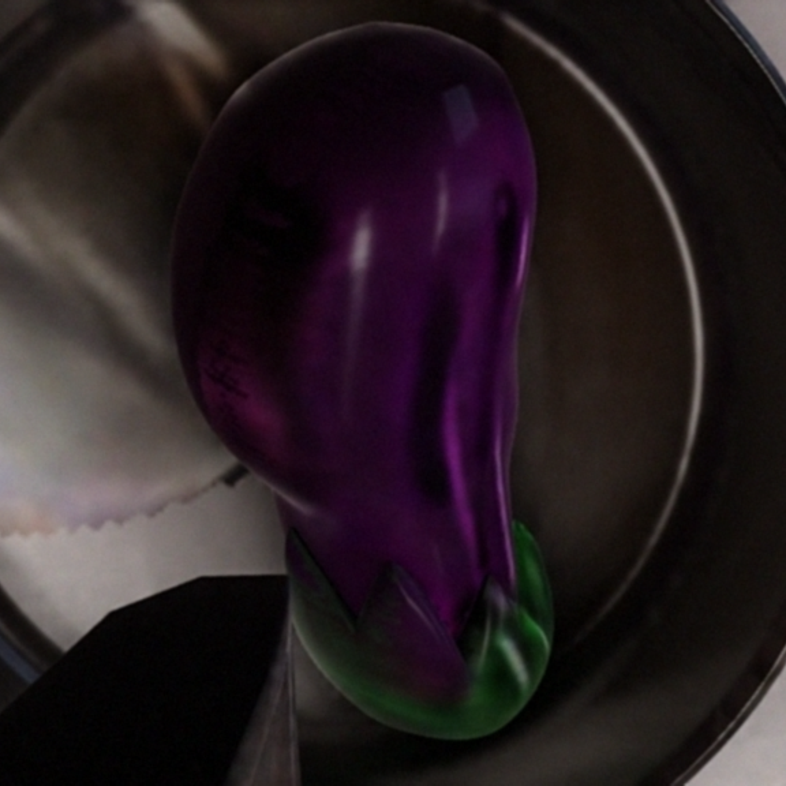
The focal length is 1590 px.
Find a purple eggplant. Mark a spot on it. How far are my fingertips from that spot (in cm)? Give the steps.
Where the fingertips would meet: at (607, 715), depth ≈ 11.0 cm
Purple eggplant: at (294, 254), depth ≈ 12.5 cm
Ahead = object depth - fingertip depth = 12.5 - 11.0 = 1.5 cm
Right of the fingertips ≈ -2.4 cm
Down from the fingertips ≈ -3.3 cm
Total distance = √(ahead² + right² + down²) = √(1.5² + (-2.4)² + (-3.3)²) = 4.3 cm
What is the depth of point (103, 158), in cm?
15.4
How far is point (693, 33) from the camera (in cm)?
14.1
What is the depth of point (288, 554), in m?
0.147
